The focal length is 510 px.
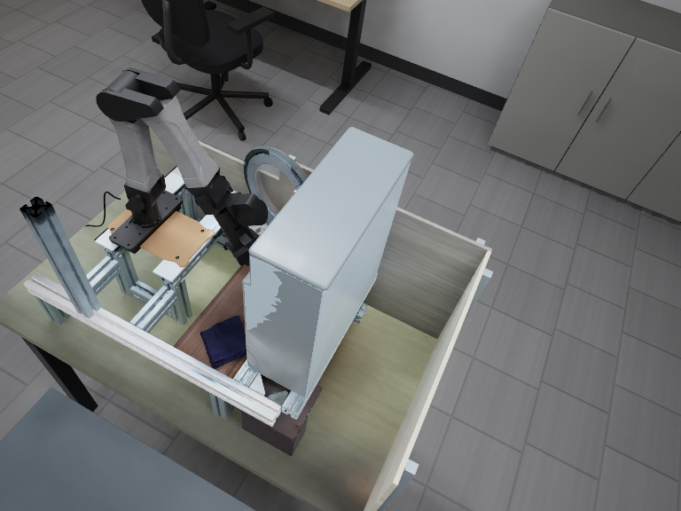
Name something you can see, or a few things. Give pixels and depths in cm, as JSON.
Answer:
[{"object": "washing machine", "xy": [309, 262], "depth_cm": 79.8}, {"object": "purple towel", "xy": [217, 346], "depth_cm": 120.4}]

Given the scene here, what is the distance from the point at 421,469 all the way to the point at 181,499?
1.093 meters

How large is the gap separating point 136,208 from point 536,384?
1.822m

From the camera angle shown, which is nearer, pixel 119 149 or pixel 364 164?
pixel 364 164

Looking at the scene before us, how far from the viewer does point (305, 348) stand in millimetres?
944

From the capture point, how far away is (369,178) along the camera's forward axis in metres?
0.931

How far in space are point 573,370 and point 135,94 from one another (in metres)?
2.133

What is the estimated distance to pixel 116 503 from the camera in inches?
43.27

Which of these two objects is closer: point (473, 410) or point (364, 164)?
point (364, 164)

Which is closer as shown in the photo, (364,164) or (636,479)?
(364,164)

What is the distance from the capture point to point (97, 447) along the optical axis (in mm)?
1163

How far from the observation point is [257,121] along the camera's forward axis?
10.104 ft

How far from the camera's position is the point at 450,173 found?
300.0 centimetres

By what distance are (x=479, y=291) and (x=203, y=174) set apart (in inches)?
25.51

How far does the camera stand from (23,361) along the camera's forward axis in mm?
2010

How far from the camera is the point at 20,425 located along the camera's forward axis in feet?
3.846

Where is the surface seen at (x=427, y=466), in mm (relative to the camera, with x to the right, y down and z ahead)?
(337, 813, 1951)

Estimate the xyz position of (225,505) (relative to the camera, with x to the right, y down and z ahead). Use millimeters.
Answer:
(-255, 554, 1122)
